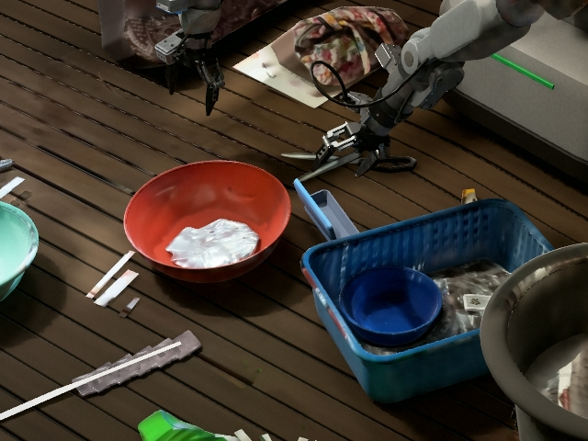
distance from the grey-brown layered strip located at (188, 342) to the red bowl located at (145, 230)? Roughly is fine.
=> 0.3 m
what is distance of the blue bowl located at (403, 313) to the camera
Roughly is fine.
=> 2.6 m
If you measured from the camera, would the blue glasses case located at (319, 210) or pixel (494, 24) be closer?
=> pixel (494, 24)
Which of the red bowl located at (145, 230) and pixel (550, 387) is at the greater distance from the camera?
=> the red bowl located at (145, 230)
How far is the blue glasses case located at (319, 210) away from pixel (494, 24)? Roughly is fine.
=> 0.6 m
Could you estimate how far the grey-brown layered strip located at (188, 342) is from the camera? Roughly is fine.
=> 2.5 m
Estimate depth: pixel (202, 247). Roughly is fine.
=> 2.7 m
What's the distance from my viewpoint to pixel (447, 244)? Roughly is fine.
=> 2.6 m
